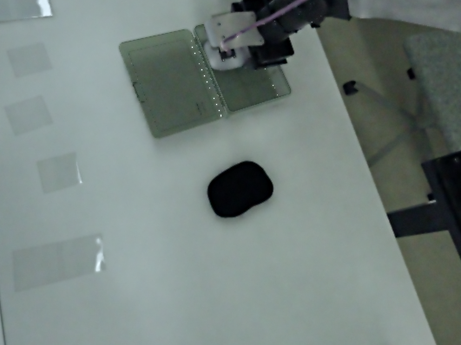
Ignore everything else; how wide is the clear rectangular strip near (69,254) (centimetres)? Roughly is fine. Just the number.
=> 5
Work out how far the translucent green organiser box near (172,75) is from the camera's viewpoint. Give it in centimetres. Roughly is fine. Just the number.
=> 64
